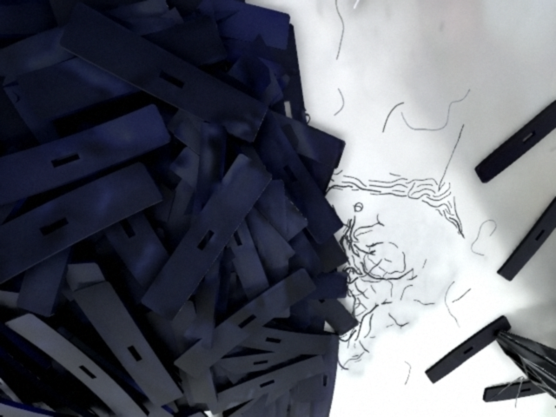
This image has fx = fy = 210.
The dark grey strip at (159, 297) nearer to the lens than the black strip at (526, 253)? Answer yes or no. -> yes
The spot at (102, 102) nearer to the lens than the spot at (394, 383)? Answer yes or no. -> yes
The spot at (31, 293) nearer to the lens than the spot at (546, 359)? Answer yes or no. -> yes
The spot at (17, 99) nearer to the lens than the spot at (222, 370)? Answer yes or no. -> yes
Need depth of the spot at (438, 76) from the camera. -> about 6.1 in
